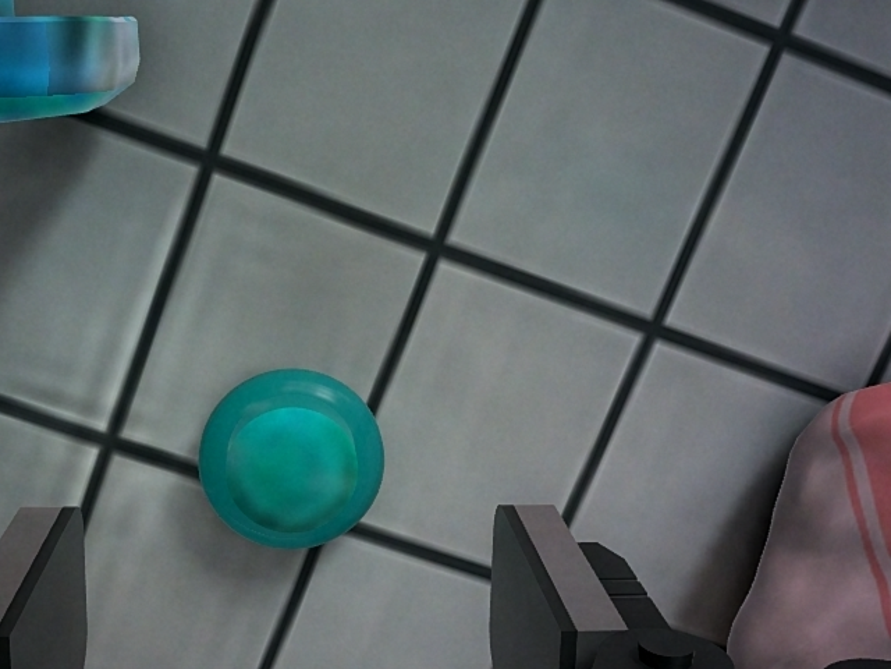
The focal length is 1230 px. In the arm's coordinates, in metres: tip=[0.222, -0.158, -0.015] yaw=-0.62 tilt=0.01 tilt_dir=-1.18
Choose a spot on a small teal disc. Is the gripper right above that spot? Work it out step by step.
Small teal disc: at (327, 475)
Spot straight below the gripper: (288, 481)
Error right in the image ≈ 0.006 m
Error up in the image ≈ 0.000 m
Image right, in the arm's axes = (cos(yaw), sin(yaw)) = (cos(-0.62), sin(-0.62)) = (0.814, -0.581)
Image up, in the arm's axes = (-sin(yaw), cos(yaw)) = (0.581, 0.814)
Move = error right × image right + error up × image up = 0.006 × (0.814, -0.581) + 0.000 × (0.581, 0.814) = (0.005, -0.003) m
Goal = tip + move = (0.222, -0.158) + (0.005, -0.003) = (0.227, -0.161) m
Length of the move = √(0.005² + (-0.003)²) = 0.006 m
Lined up (within 0.02 m)? 0.006 < 0.02, so yes
